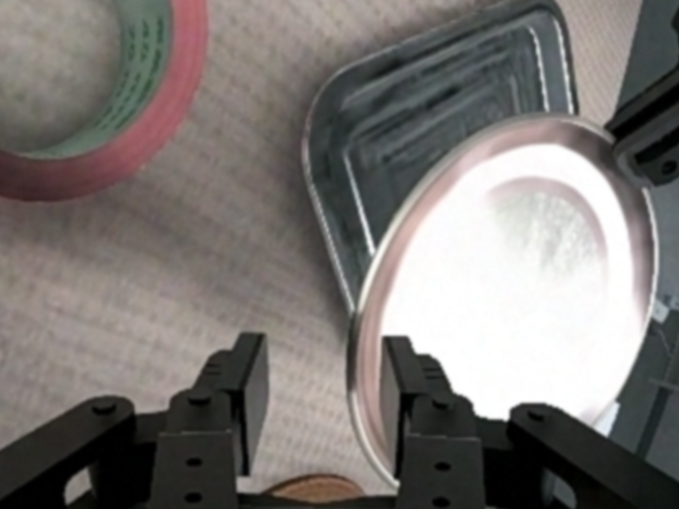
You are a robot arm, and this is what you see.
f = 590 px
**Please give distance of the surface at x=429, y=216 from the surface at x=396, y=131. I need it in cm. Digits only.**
15.6

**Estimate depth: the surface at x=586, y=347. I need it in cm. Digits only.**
21.9

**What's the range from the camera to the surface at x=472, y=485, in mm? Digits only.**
78

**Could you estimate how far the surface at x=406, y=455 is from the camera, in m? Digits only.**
0.086

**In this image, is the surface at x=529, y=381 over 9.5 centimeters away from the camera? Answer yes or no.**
yes

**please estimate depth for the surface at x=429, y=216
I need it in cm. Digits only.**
16.8

